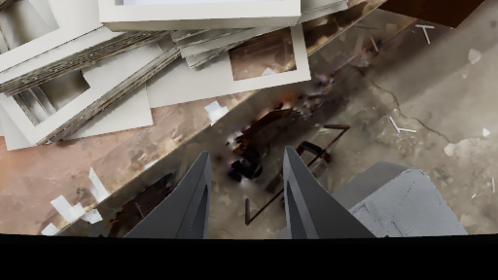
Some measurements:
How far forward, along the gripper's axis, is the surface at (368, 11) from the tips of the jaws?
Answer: 6.0 inches.
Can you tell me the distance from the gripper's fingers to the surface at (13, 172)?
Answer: 8.7 inches.
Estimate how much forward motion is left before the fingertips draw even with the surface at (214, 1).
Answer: 4.2 inches.
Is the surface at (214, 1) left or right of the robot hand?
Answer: Left.
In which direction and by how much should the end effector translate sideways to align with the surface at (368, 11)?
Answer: Right by 3.8 inches.
